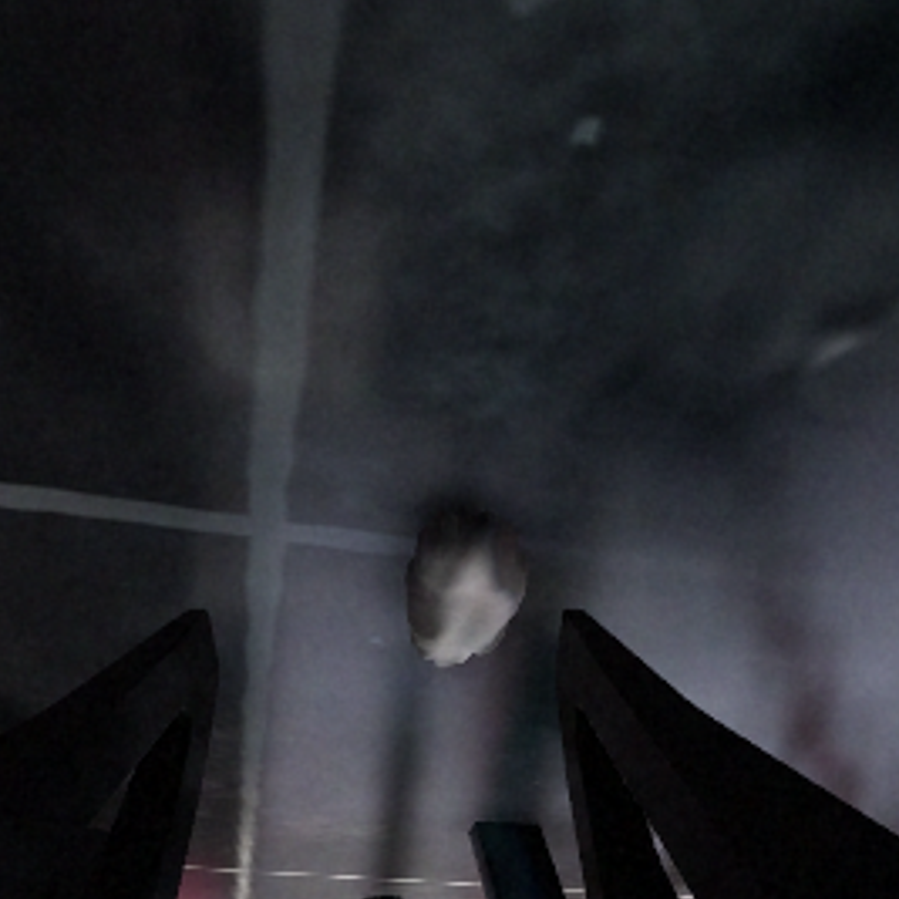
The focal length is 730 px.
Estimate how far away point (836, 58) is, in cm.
7.9
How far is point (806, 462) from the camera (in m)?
0.133
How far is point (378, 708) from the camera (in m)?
0.237
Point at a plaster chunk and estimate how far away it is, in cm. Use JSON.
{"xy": [462, 607], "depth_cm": 15.9}
